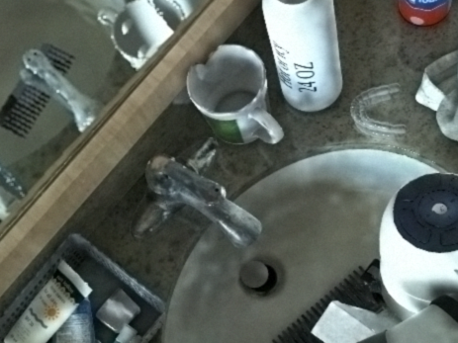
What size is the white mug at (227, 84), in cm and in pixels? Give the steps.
True size ≈ 12.5 cm
Edge pixels: (217, 47), (244, 143)
Size in pixels = √((244 - 217)² + (143 - 47)²) = 100 px
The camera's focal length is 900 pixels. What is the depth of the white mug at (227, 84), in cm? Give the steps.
Distance = focal length · true size / size in pixels = 900 · 12.5 / 100 = 112.5 cm
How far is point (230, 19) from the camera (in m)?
1.072
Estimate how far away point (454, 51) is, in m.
1.089
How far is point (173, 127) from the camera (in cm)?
112.5
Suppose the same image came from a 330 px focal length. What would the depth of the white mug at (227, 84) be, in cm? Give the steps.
Distance = focal length · true size / size in pixels = 330 · 12.5 / 100 = 41.2 cm
